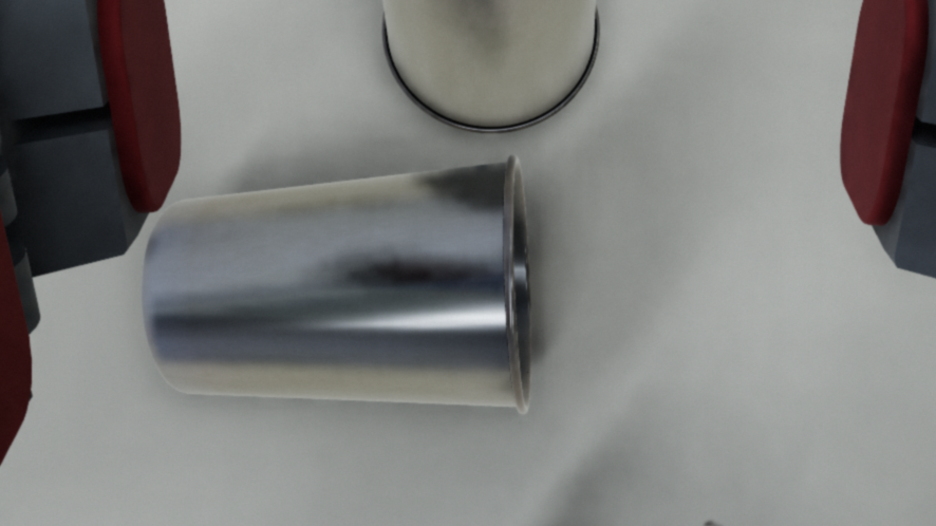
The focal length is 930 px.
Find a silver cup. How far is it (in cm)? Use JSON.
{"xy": [374, 297], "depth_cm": 19.6}
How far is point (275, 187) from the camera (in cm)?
25.4
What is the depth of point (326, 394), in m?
0.212
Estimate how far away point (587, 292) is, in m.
0.252
